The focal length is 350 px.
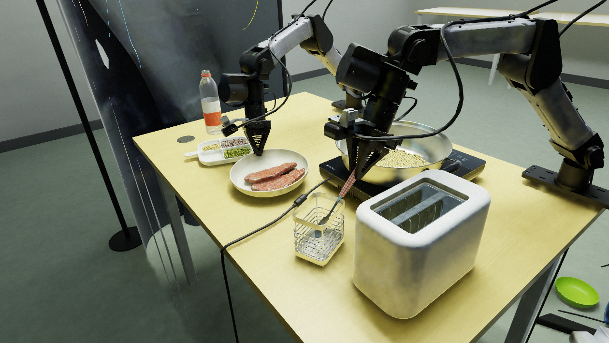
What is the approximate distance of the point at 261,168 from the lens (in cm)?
99.0

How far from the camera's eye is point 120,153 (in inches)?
64.45

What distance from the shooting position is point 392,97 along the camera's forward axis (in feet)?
2.034

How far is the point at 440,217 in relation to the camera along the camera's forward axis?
0.532m

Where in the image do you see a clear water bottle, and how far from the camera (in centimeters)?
(209, 102), 119.4 centimeters

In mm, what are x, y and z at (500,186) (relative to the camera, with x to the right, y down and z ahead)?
(503, 38, 898)

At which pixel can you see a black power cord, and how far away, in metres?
(298, 201), 0.836 metres

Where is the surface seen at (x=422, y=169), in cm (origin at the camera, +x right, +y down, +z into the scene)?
(25.5, -0.4, 75.9)

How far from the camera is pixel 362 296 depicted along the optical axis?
616 mm

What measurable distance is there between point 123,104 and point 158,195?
1.724ft

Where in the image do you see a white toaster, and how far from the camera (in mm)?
[411,252], 494 mm

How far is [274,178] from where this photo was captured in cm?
91.9

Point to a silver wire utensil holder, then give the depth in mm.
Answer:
(332, 249), 688 mm

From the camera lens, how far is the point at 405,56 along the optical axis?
58.3cm

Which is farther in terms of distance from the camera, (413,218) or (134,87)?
(134,87)

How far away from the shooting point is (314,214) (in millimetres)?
828

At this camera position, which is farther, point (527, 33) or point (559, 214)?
point (559, 214)

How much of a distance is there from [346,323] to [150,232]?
1618 mm

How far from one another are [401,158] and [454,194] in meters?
0.333

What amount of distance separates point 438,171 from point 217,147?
73.1 cm

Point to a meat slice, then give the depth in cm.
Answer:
(285,168), 94.0 cm

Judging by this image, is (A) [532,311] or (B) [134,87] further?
(B) [134,87]
